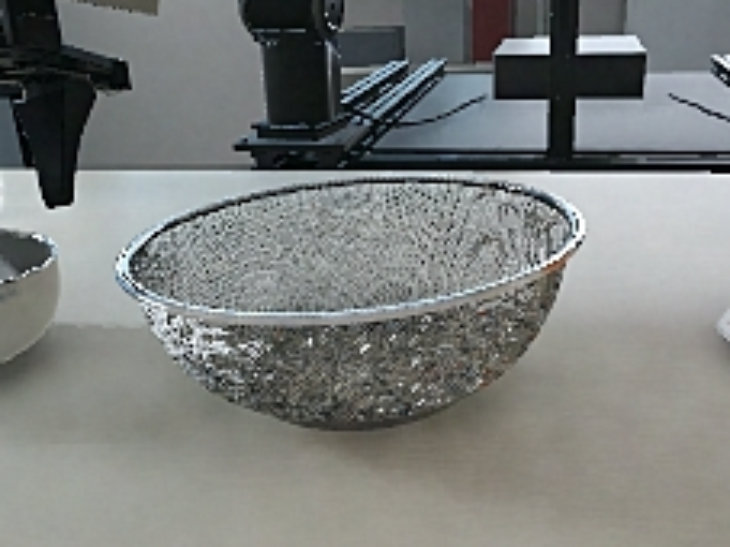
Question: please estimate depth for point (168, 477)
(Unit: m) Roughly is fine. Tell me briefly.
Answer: About 0.35 m from the camera.

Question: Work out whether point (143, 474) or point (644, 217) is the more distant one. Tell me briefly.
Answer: Probably point (644, 217).

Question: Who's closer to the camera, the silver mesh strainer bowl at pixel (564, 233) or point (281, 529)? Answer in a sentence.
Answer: Point (281, 529) is nearer.

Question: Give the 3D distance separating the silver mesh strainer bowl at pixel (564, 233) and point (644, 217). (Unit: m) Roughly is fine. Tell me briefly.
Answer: Roughly 0.31 m.

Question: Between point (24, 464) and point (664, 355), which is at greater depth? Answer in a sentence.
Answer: Point (664, 355) is more distant.

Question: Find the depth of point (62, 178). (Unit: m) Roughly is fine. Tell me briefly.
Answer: Roughly 0.51 m.

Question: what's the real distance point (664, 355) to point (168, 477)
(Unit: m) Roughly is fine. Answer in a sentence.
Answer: I get 0.26 m.

